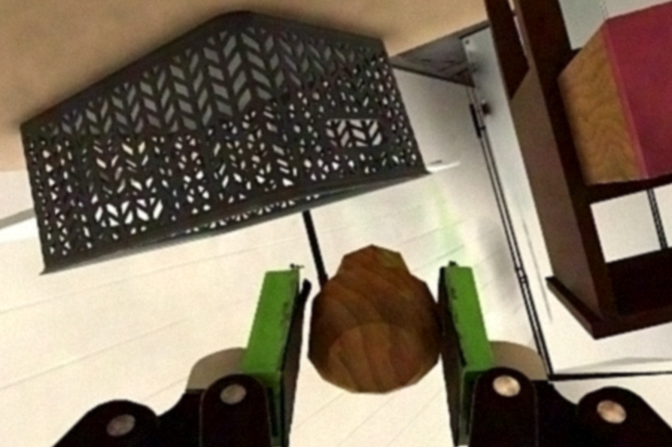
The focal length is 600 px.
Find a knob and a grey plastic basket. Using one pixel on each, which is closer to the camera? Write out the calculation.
Knob: at (353, 341), depth ~ 13.7 cm
Grey plastic basket: at (301, 58), depth ~ 43.2 cm
Depths: 13.7 < 43.2
Closer: knob
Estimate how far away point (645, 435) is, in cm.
10.4
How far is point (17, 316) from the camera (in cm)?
167.5
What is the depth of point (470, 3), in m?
0.515
